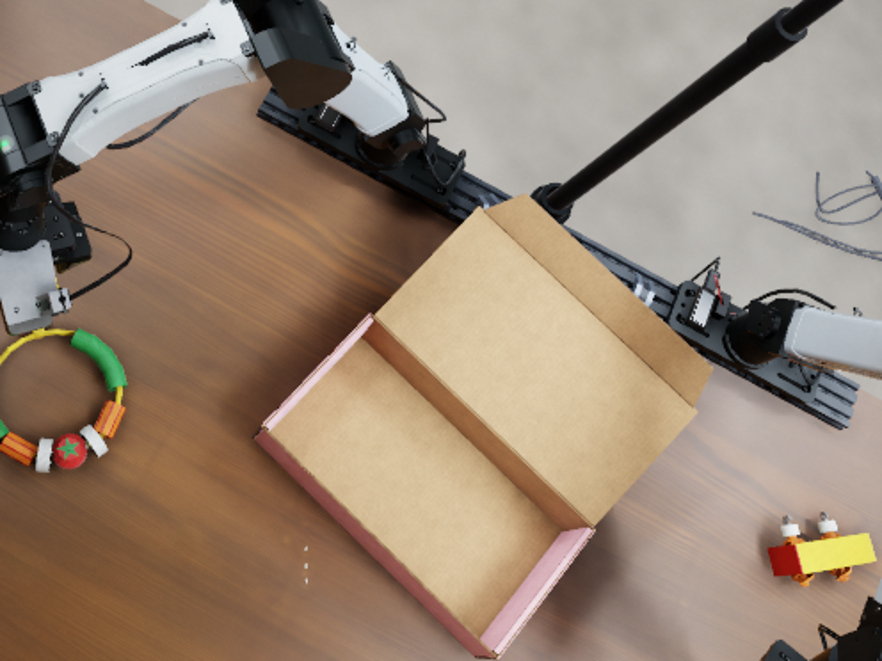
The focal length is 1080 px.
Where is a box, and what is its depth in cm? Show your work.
Position in the image: (475, 471)
Edge pixels: (369, 552), (627, 286)
Size in pixels = √((627 - 369)² + (552 - 286)²) = 371 px
Physical size ≈ 38.7 cm
Depth = focal length × physical size / size in pixels = 1080 × 38.7 / 371 = 112.7 cm
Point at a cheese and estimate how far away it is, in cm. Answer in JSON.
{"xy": [785, 557], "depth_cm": 122.0}
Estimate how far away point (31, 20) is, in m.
1.275
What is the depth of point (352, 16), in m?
2.285
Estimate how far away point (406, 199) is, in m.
1.303
